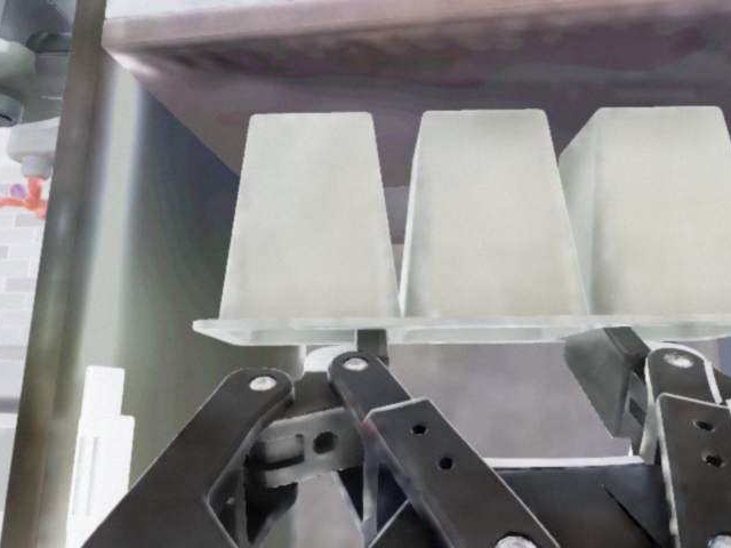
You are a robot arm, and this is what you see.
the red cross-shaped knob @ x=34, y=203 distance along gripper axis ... 0.282 m
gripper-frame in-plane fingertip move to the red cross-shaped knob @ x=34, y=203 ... left: 0.269 m, down: 0.040 m
